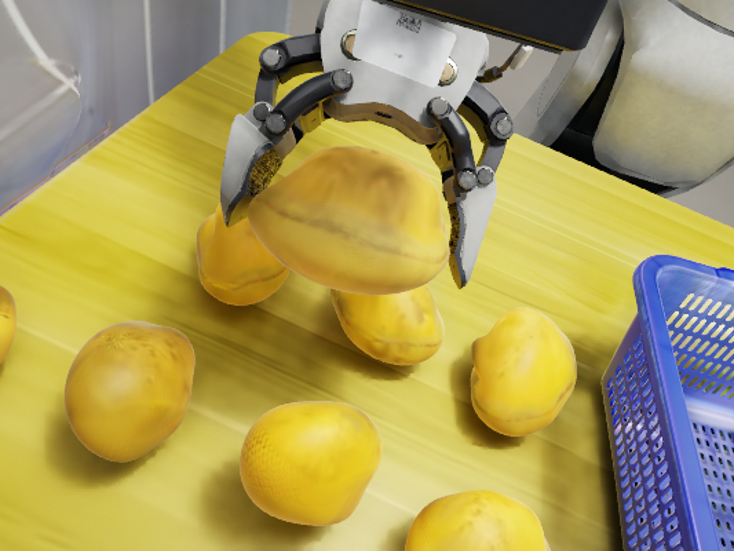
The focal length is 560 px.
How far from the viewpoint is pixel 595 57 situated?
0.623 meters

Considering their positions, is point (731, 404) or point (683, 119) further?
point (683, 119)

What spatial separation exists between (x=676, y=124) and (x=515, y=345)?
386 mm

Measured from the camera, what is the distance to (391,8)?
24.0cm

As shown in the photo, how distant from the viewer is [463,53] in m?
0.243

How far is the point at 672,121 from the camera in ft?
1.925

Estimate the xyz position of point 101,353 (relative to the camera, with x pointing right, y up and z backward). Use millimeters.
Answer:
(-130, -38, -281)

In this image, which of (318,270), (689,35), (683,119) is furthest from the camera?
(683,119)

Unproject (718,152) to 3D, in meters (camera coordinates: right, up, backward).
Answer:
(0.386, 0.136, -0.607)

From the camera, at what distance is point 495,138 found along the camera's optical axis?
0.255 m

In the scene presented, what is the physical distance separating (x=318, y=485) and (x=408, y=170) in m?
0.145

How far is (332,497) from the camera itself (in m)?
0.259

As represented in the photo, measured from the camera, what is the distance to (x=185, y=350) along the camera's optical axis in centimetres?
31.6

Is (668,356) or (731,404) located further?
(731,404)

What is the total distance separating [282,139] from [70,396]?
158 mm

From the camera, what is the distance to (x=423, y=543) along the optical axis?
0.282m

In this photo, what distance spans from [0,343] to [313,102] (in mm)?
223
